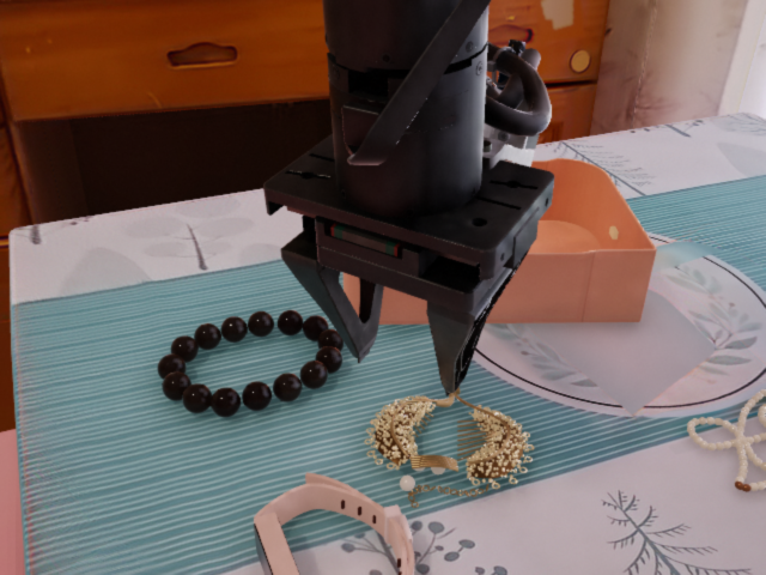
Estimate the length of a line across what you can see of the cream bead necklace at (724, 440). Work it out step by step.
Actual size ≈ 3.4 cm
Edge pixels: (694, 440), (760, 440)
Apparent size = 760 - 694 = 66 px
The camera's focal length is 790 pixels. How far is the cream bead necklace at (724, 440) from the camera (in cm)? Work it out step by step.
Distance = focal length × actual size / apparent size = 790 × 3.4 / 66 = 40.7 cm
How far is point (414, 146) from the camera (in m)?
0.274
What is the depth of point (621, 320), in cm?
48.7
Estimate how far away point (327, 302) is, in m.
0.342
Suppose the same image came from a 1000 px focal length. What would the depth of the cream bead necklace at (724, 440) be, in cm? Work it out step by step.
Distance = focal length × actual size / apparent size = 1000 × 3.4 / 66 = 51.5 cm
